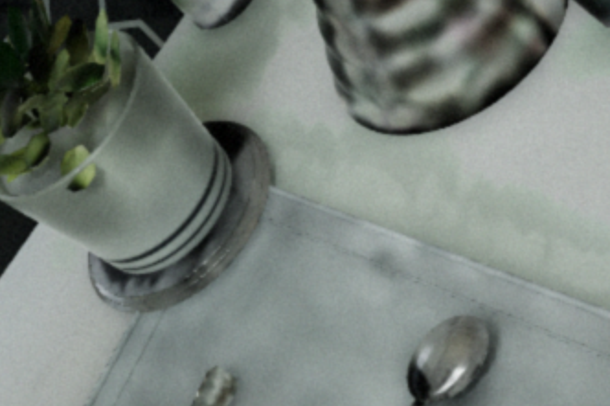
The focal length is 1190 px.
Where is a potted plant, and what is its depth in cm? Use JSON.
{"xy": [96, 112], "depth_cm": 69.3}
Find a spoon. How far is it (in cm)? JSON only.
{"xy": [469, 338], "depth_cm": 57.4}
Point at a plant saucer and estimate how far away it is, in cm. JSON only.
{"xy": [239, 142], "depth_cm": 76.1}
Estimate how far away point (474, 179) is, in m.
0.657
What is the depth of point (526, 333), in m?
0.582
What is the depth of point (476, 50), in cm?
66.4
